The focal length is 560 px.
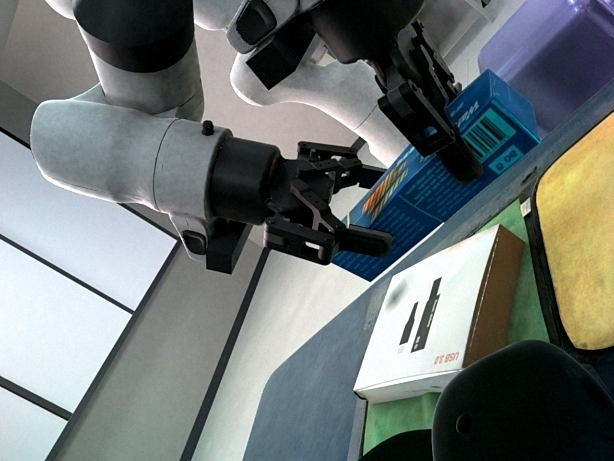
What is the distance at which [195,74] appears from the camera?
1.764 feet

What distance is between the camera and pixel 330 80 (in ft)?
3.16

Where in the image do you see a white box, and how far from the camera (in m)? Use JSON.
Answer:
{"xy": [428, 329], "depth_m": 0.602}

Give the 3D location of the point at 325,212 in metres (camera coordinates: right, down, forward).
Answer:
(0.016, -0.015, 0.467)

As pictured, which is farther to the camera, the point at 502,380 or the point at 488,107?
the point at 488,107

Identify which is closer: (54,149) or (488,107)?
(488,107)

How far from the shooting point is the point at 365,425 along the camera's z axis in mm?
672

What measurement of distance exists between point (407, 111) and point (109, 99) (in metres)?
0.31

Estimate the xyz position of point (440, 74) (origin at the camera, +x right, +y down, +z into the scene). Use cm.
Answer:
(10.2, -12.0, 42.9)

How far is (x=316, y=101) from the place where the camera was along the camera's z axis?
3.248 ft

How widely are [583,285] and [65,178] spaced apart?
0.47m

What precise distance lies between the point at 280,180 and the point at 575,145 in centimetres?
35.1

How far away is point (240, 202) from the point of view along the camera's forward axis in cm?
48.1

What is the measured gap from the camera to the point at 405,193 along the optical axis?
17.63 inches

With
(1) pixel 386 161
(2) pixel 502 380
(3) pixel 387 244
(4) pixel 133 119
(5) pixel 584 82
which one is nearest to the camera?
(2) pixel 502 380

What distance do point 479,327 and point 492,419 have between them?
0.19m

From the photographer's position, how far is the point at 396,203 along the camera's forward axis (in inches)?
17.94

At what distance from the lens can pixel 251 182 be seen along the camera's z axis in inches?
18.67
